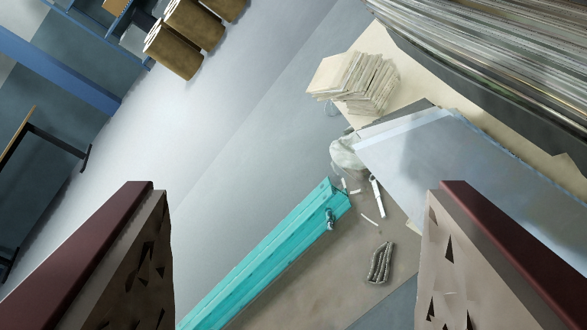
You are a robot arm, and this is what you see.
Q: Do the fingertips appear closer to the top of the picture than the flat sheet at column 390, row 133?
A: no
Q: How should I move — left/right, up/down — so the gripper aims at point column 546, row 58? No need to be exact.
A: 12 cm right, 1 cm up
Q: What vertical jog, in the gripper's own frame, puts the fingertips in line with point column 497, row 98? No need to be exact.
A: 2 cm down
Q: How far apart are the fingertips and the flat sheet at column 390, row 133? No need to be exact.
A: 39 cm
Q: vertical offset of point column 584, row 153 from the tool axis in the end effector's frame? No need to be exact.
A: 4 cm down
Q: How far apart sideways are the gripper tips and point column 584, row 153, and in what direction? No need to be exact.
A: 15 cm right
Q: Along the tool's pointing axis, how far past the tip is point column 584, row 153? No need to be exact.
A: 18 cm
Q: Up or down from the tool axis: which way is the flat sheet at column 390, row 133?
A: down
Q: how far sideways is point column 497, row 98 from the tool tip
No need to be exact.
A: 13 cm right
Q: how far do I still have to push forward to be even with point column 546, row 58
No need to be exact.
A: 18 cm
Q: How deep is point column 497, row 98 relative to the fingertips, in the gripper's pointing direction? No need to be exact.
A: 26 cm
